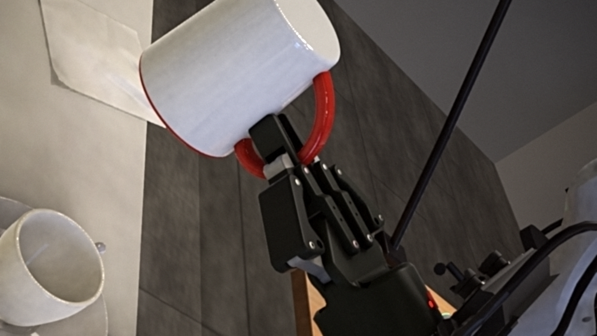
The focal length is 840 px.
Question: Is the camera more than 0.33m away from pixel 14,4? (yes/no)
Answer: Yes

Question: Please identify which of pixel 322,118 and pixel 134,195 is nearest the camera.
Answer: In the comparison between pixel 322,118 and pixel 134,195, the closer to the camera is pixel 322,118.

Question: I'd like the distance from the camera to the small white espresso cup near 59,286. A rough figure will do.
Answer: The small white espresso cup near 59,286 has a depth from the camera of 0.50m.

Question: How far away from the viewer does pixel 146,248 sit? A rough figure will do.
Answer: From where the picture was taken, pixel 146,248 is about 2.21m away.

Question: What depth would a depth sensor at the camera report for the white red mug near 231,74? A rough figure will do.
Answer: The white red mug near 231,74 appears at a camera distance of 0.53m.

